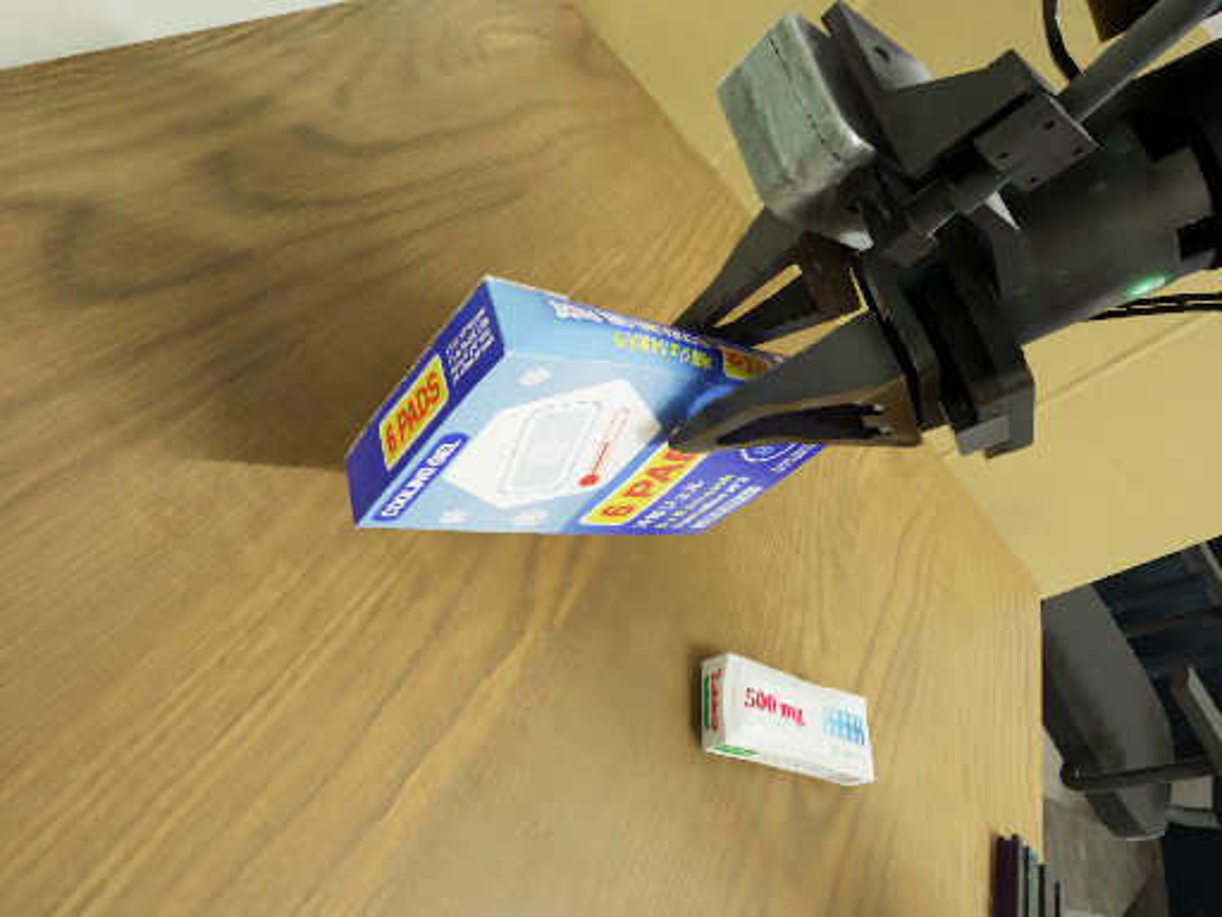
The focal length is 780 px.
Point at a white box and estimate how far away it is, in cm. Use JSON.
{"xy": [776, 727], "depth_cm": 43.5}
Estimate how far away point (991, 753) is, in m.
0.637
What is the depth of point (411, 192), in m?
0.471
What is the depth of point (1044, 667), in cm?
141.4
